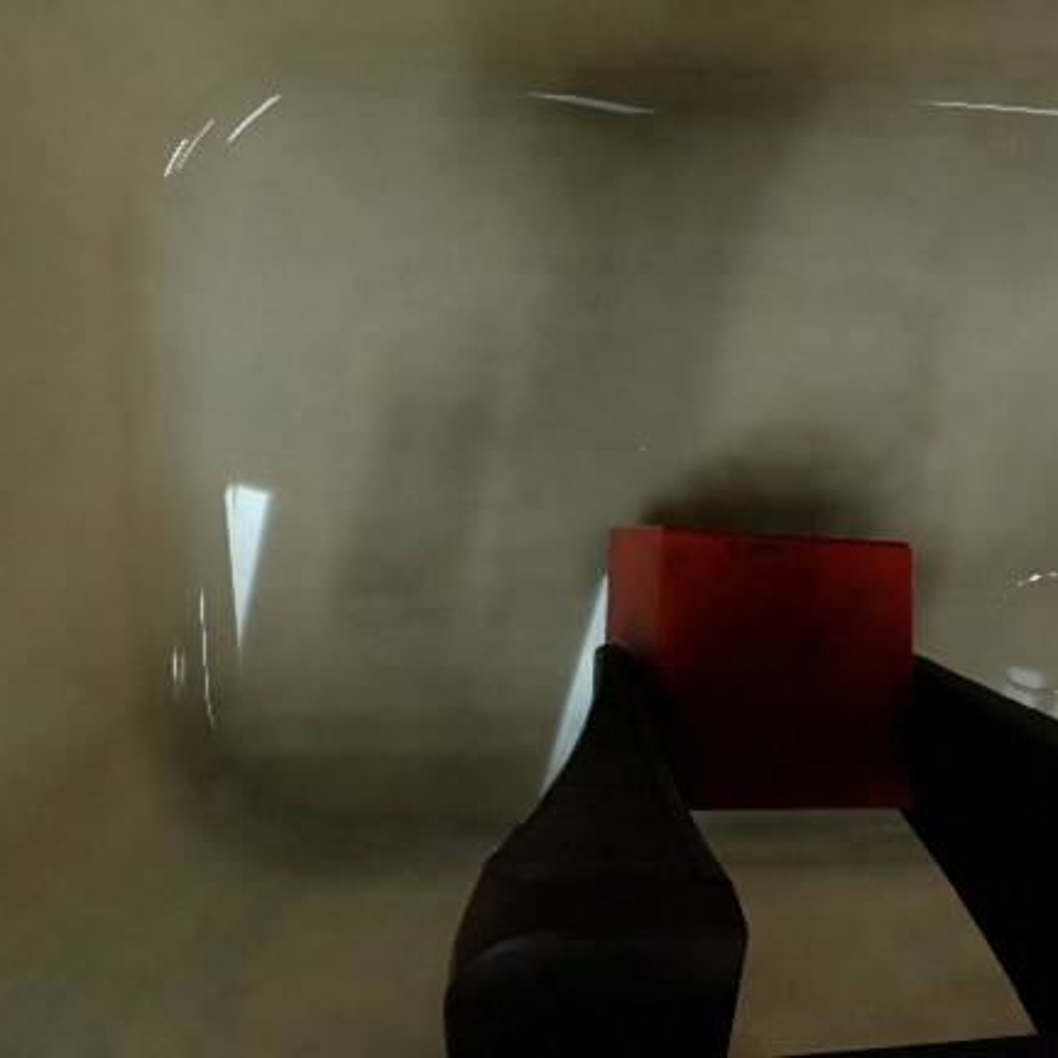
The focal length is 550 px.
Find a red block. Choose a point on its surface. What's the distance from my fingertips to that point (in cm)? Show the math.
Where the fingertips would meet: at (742, 680), depth ≈ 11.9 cm
Red block: at (831, 662), depth ≈ 9.9 cm
Forward = object depth - fingertip depth = 9.9 - 11.9 = -2.0 cm
Right of the fingertips ≈ 0.9 cm
Down from the fingertips ≈ -0.9 cm
Straight-line distance = sqrt(forward^2 + right^2 + down^2) = sqrt((-2.0)^2 + 0.9^2 + (-0.9)^2) = 2.4 cm
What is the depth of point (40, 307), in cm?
11.9
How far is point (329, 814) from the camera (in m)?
0.17
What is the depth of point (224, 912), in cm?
13.8
